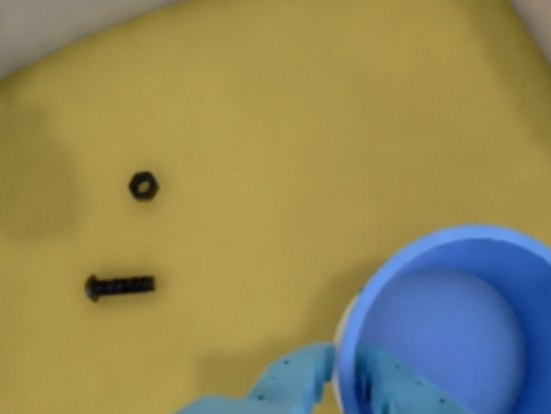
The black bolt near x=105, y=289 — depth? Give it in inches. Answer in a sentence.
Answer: In camera coordinates, the black bolt near x=105, y=289 has a depth of 8.6 in.
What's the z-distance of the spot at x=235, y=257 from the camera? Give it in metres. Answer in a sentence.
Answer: From where the picture was taken, the spot at x=235, y=257 is about 0.230 m away.
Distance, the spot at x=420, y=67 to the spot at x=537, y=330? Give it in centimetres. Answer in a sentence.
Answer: The segment joining the spot at x=420, y=67 and the spot at x=537, y=330 has a length of 15.4 cm.
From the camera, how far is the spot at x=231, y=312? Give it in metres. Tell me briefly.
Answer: The spot at x=231, y=312 is at a depth of 0.223 m.
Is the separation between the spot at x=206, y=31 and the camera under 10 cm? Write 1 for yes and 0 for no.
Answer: 0
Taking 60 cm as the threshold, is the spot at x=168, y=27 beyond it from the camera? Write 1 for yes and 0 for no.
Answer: 0
